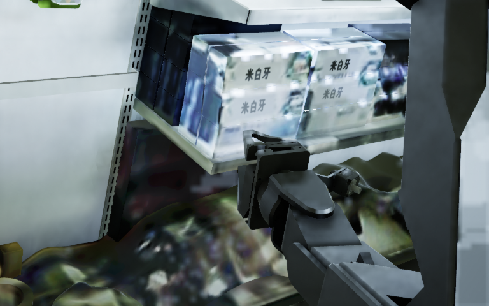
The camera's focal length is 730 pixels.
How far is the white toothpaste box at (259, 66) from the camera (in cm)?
142.7
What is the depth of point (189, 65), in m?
1.360
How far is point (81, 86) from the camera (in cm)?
139.0
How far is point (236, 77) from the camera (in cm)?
131.1
